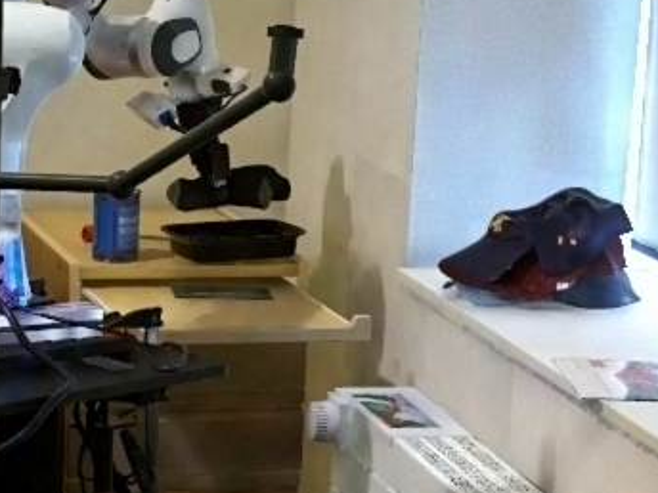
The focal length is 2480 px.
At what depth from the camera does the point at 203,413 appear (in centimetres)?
401.7

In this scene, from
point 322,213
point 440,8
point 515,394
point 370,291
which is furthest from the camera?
point 322,213

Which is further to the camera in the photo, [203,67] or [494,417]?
[203,67]

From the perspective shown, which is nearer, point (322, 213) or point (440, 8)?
point (440, 8)

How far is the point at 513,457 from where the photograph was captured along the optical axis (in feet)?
10.90

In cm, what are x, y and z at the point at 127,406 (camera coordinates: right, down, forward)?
(-32.1, 25.4, 396.6)

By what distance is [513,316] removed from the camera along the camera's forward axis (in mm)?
3466

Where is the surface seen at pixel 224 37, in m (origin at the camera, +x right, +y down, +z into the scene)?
(-0.187, -0.377, 4.480)

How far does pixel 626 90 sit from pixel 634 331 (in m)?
0.58

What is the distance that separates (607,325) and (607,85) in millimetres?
549

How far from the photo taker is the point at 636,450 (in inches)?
114.15

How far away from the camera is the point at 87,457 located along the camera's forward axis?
3961 mm

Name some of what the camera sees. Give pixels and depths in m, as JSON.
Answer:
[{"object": "black container", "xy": [203, 239], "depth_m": 3.960}, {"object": "dark red cap", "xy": [525, 283], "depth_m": 3.517}, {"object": "black sock", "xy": [251, 184], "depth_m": 3.971}, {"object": "dark blue cap", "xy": [553, 230], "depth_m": 3.520}]

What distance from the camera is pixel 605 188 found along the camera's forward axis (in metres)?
3.87

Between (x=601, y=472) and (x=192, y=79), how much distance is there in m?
1.19

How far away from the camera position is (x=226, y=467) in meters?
4.04

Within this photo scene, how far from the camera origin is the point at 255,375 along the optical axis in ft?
13.19

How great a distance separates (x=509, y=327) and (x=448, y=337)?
23.3 cm
